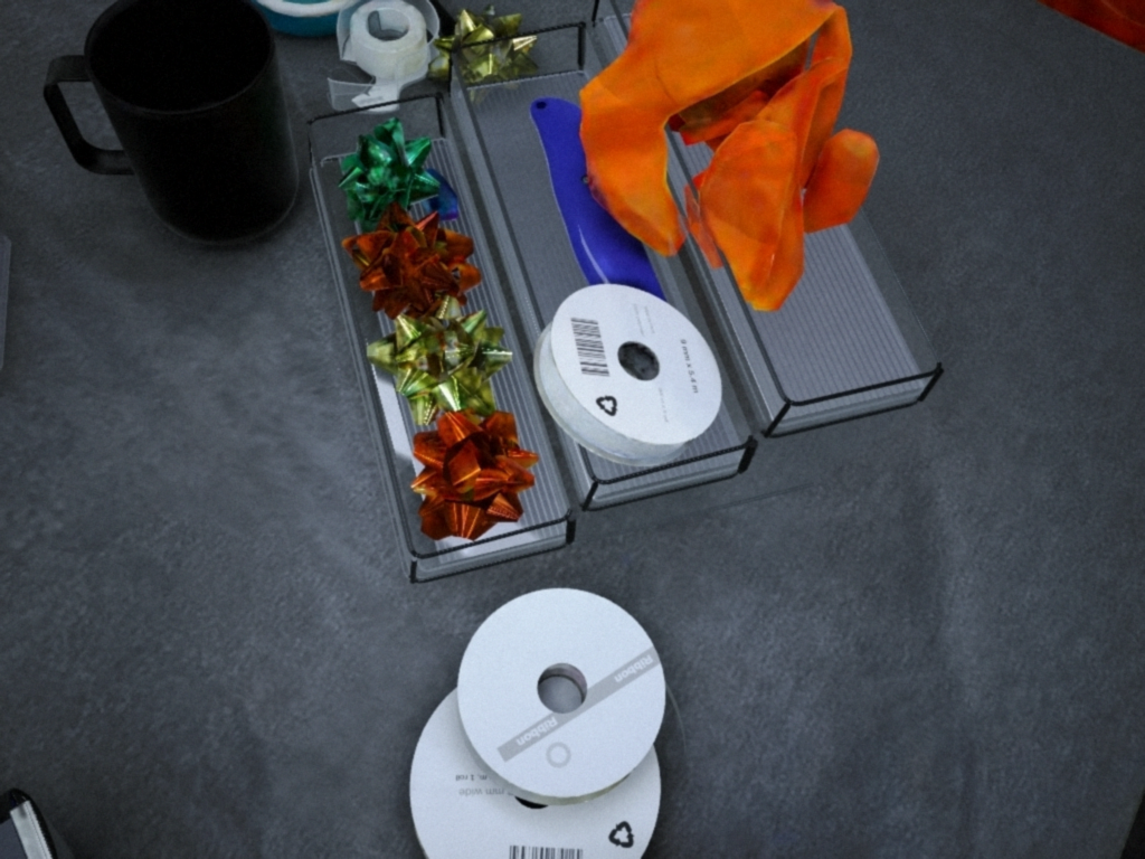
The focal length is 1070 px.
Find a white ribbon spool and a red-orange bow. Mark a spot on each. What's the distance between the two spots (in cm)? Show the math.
White ribbon spool: at (603, 326), depth ≈ 46.0 cm
Red-orange bow: at (489, 472), depth ≈ 47.1 cm
Gap in the image plane ≈ 8.1 cm
Depth gap = 47.1 - 46.0 = 1.1 cm
Straight-line distance = √(gap in the image plane² + depth gap²) = √(8.1² + 1.1²) = 8.2 cm
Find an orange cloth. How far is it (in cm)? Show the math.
Location: (772, 107)
Edge pixels: (624, 52), (864, 200)
Apparent size = √((864 - 624)² + (200 - 52)²) = 282 px
Real size ≈ 12.6 cm
Depth = focal length × real size / apparent size = 1070 × 12.6 / 282 = 47.8 cm
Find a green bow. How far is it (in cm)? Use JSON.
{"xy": [369, 168], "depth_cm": 53.1}
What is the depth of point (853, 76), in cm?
65.6
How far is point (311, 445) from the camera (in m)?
0.514
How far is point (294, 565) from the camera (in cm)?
48.3
